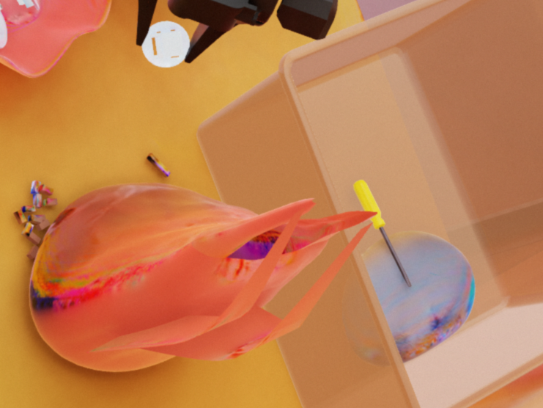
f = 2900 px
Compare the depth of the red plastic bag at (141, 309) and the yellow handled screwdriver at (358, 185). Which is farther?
yellow handled screwdriver
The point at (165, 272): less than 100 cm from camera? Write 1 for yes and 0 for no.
0
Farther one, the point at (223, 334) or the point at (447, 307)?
point at (447, 307)
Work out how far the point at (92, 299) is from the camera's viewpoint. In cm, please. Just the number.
201
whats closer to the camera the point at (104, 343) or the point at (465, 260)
point at (104, 343)
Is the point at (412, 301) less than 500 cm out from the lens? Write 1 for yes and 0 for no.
1
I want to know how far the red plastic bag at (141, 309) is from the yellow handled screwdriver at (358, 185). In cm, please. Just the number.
39
